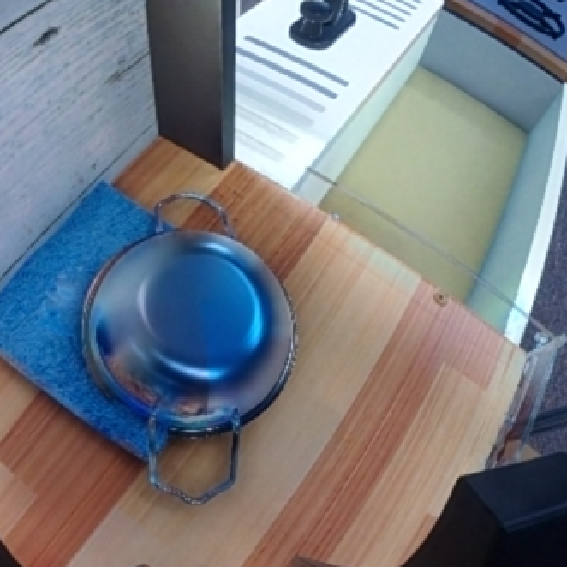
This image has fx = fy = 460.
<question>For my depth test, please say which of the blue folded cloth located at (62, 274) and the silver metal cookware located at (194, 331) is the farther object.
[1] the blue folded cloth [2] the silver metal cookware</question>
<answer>[1]</answer>
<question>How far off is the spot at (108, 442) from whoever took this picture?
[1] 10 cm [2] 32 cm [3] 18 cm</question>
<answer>[3]</answer>
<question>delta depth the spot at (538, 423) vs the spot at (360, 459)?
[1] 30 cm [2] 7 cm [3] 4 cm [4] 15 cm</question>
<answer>[1]</answer>
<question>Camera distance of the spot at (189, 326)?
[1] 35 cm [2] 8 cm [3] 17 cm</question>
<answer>[3]</answer>
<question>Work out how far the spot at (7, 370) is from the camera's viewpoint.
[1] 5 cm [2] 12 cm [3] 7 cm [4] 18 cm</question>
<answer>[4]</answer>
